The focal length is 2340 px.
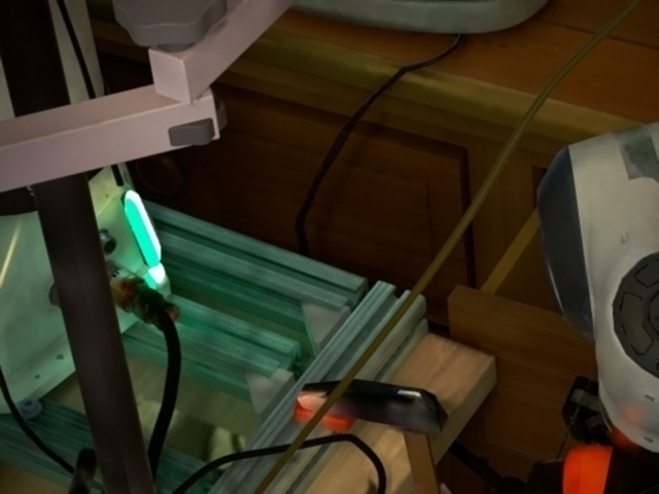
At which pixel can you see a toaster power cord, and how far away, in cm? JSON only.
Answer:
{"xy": [306, 209], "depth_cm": 174.4}

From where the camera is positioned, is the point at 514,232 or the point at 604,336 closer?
the point at 604,336

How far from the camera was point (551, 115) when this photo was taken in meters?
1.618

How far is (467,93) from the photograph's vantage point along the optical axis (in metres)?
1.643

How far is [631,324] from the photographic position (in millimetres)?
1238

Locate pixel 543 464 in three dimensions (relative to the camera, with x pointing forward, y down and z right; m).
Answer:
(1.393, 0.130, 0.127)

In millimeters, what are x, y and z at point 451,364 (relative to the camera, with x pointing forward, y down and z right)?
(1624, 82, 85)

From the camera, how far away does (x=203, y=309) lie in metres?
1.635

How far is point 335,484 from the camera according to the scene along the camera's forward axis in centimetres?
155.3

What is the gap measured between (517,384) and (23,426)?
0.362 meters

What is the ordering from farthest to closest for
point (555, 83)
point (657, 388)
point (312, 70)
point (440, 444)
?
point (312, 70) → point (440, 444) → point (657, 388) → point (555, 83)

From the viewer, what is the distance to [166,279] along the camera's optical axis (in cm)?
164.2

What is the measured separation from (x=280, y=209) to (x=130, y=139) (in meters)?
0.860

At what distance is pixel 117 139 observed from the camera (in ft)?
3.302

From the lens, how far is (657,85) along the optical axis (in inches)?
63.67

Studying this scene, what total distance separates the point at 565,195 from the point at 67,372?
43.8 centimetres

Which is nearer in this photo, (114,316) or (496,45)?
(114,316)

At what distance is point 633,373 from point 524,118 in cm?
16.2
